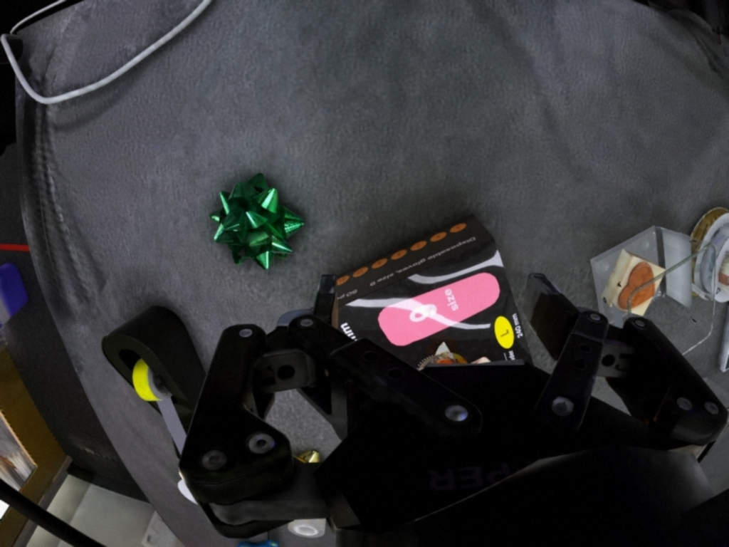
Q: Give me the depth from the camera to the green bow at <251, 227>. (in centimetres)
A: About 24.8 cm from the camera.
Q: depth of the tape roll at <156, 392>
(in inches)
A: It's about 10.9 in away.
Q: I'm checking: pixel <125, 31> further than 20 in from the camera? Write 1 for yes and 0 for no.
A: 0
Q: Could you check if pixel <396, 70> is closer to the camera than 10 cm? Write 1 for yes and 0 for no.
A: 0
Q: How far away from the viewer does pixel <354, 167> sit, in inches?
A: 10.2 in, roughly.
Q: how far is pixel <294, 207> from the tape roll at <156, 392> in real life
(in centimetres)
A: About 20.2 cm, straight-line.
